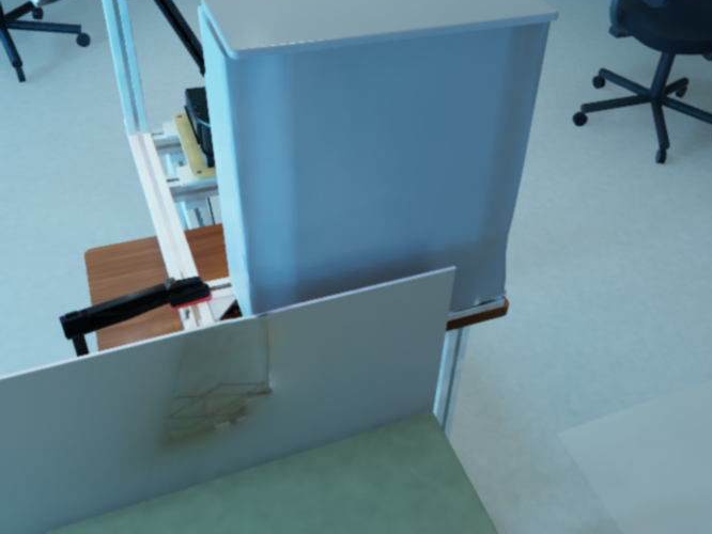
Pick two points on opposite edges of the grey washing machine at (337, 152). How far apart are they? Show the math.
Physical size: about 39.7 cm
Edge pixels: (215, 164), (529, 135)
Size in pixels = sqrt((529 - 215)^2 + (164 - 135)^2) = 315 px
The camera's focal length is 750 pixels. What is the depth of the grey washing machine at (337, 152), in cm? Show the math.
Distance = focal length * physical size / size in pixels = 750 * 39.7 / 315 = 94.5 cm
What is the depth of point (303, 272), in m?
0.947
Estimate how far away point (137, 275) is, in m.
1.167
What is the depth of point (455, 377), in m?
1.289
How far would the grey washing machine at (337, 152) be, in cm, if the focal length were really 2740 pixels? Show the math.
Distance = focal length * physical size / size in pixels = 2740 * 39.7 / 315 = 345.3 cm
